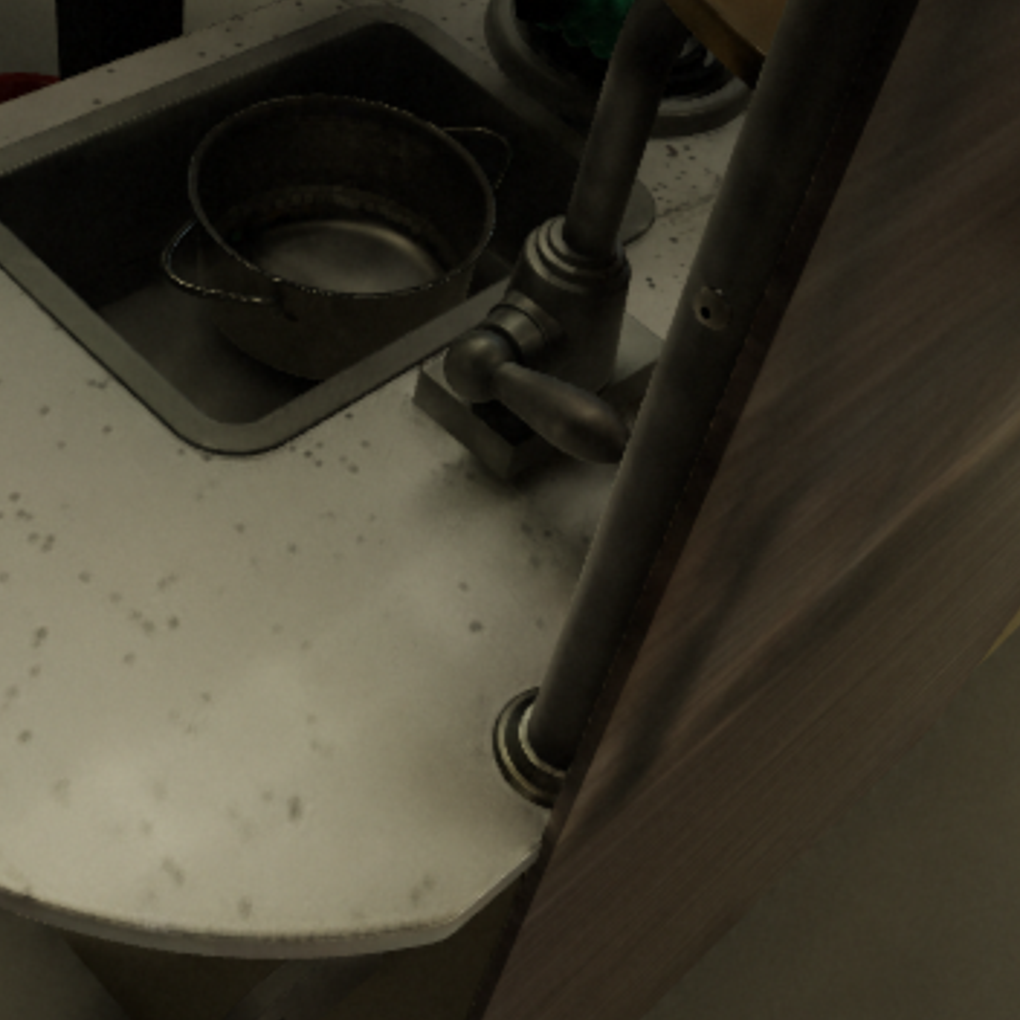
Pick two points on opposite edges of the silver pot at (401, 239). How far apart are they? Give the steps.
Actual span ≈ 12.6 cm
Edges: (188, 186), (471, 278)
Span in the image = √((471 - 188)² + (278 - 186)²) = 298 px
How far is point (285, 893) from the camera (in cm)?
45.6
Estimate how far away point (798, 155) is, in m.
0.308
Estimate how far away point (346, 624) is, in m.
0.518
